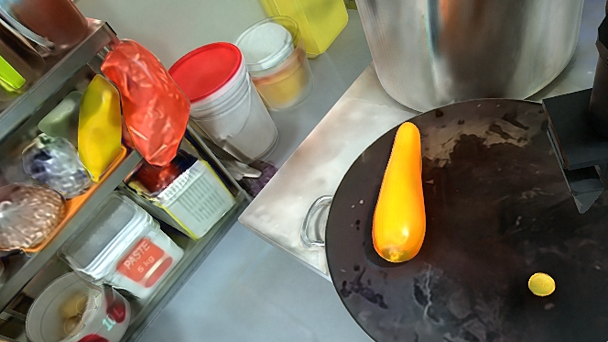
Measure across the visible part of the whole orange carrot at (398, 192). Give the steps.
Real span ~ 4.7 cm
Endpoints: (380, 192), (422, 192)
Span in the image = 422 - 380 = 42 px
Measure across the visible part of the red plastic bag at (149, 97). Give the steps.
Real span ~ 16.2 cm
Endpoints: (123, 117), (173, 80)
Span in the image = sqrt((173 - 123)**2 + (117 - 80)**2) = 62 px
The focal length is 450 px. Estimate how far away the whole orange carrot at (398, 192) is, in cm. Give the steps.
Depth = focal length * real span / span in the image = 450 * 4.7 / 42 = 50.4 cm
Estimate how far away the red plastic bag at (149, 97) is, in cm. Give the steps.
Depth = focal length * real span / span in the image = 450 * 16.2 / 62 = 117.6 cm
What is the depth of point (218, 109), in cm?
153.8
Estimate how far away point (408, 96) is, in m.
0.637
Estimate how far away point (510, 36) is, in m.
0.517
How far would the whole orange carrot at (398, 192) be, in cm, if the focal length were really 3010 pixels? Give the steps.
Depth = focal length * real span / span in the image = 3010 * 4.7 / 42 = 336.8 cm
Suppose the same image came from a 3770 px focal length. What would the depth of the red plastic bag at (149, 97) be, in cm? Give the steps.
Depth = focal length * real span / span in the image = 3770 * 16.2 / 62 = 985.1 cm
